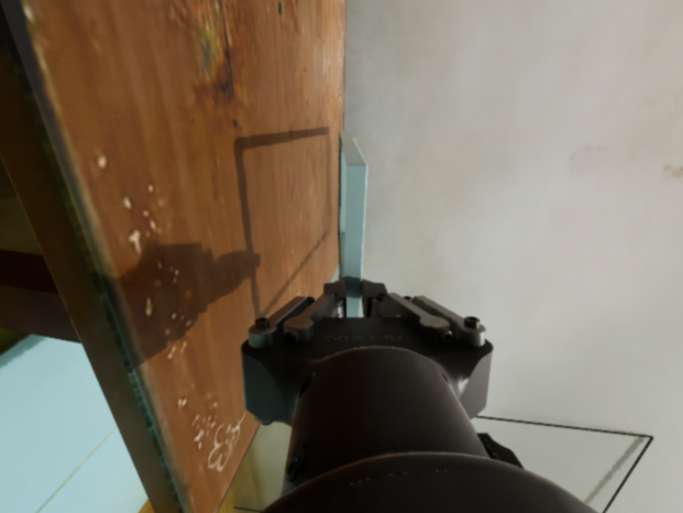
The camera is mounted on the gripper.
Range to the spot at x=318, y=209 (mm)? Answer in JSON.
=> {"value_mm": 394}
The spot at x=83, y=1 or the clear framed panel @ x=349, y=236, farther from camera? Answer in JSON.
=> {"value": "clear framed panel @ x=349, y=236"}
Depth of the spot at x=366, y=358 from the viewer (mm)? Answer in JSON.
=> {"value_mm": 86}
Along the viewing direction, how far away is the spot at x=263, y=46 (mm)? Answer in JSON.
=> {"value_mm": 219}
